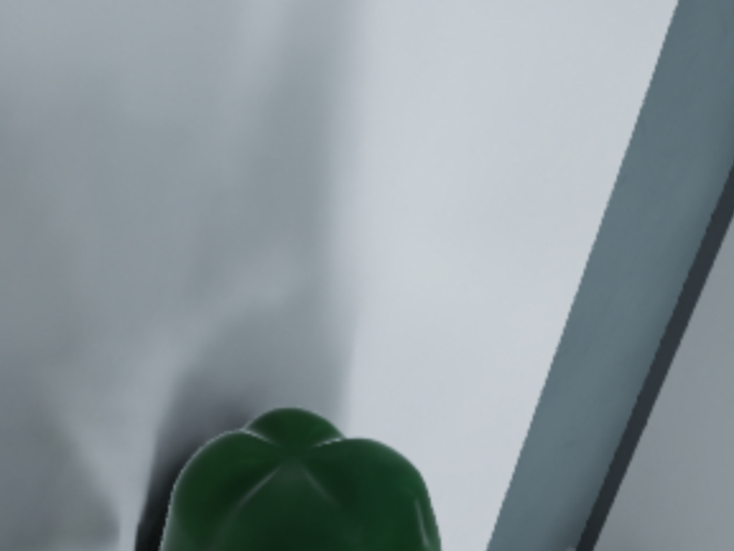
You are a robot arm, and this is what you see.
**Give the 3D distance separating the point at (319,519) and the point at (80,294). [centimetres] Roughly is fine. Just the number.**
6

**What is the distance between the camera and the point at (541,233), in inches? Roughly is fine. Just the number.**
10

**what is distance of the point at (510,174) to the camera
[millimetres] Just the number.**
228

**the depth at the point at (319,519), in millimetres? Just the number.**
137

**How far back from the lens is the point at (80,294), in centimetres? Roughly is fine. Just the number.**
13

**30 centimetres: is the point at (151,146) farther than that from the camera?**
no

